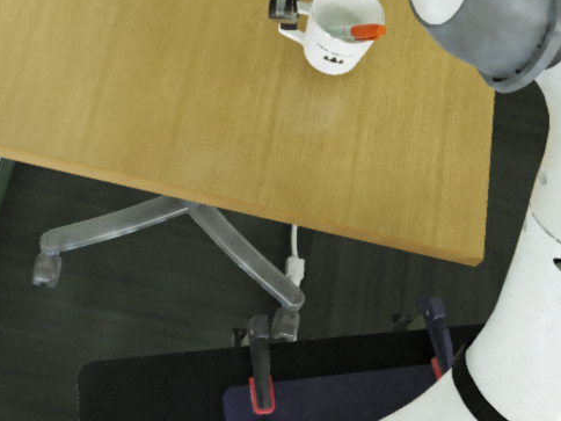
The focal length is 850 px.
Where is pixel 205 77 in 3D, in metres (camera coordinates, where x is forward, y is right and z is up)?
(1.119, -0.099, 0.177)

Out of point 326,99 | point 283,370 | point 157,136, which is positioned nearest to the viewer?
point 283,370

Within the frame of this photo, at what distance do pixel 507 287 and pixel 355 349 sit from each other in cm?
48.8

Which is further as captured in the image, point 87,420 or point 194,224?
point 194,224

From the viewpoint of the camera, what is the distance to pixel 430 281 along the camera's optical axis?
1892 mm

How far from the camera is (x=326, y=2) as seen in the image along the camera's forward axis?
1092mm

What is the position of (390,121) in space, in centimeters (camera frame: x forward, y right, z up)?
(114.7, 14.8, 12.1)

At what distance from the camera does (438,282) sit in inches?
74.62

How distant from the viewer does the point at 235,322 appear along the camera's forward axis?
1.766 m

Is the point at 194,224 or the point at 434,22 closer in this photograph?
the point at 434,22

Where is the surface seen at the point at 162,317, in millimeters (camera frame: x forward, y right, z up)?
(1740, -243, -220)

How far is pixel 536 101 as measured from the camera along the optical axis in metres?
2.148

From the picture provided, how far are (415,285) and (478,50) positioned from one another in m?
1.484

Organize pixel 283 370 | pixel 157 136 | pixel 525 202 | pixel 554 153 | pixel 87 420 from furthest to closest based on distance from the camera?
pixel 525 202
pixel 157 136
pixel 283 370
pixel 87 420
pixel 554 153

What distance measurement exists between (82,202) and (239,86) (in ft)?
2.587

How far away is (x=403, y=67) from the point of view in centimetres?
118.5

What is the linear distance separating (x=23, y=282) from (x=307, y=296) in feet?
1.942

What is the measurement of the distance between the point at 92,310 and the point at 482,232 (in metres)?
0.906

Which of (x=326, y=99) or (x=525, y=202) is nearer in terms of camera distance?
(x=326, y=99)

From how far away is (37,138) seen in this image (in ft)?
3.409

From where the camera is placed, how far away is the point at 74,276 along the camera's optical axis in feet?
5.700

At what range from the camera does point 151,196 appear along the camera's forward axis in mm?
1841

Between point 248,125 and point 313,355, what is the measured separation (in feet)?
1.058
